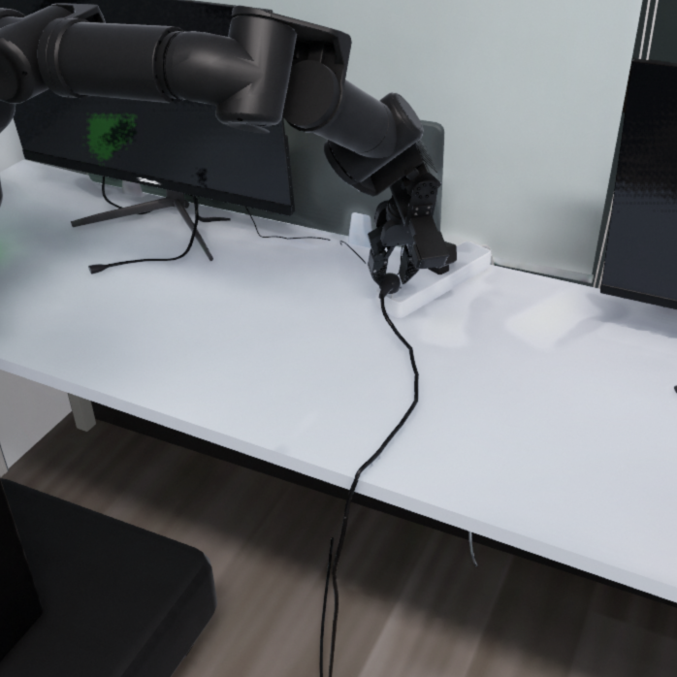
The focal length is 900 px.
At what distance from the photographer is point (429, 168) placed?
4.154ft

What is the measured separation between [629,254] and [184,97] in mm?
693

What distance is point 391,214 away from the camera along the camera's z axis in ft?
4.44

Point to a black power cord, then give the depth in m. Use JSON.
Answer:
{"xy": [411, 354], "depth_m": 1.388}

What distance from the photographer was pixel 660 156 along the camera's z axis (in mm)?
1209

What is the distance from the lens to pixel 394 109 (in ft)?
3.89

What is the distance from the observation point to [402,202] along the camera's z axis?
133.9cm

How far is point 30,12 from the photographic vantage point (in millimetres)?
1609

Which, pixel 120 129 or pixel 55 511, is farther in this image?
pixel 55 511

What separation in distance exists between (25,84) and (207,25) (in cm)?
46.7

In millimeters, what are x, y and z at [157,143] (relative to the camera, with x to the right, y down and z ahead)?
(-336, -364, 1666)

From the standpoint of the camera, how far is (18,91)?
108.1 cm

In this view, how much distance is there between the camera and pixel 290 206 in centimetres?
161.6

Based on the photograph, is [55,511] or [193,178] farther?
[55,511]

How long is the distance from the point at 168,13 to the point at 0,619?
106.5 cm

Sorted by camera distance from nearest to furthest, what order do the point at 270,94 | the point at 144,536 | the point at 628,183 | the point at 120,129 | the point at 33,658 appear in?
the point at 270,94, the point at 628,183, the point at 33,658, the point at 120,129, the point at 144,536

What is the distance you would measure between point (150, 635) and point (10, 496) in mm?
499

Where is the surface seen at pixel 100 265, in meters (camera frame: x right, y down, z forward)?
(-0.444, -0.136, 1.672)
